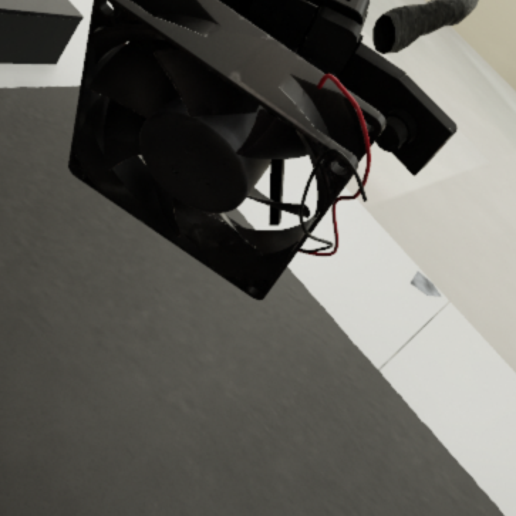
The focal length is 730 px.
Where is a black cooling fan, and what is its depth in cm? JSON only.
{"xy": [169, 64], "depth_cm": 22.1}
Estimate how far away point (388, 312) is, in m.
0.749
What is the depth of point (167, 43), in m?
0.236
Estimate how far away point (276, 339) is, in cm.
57.5
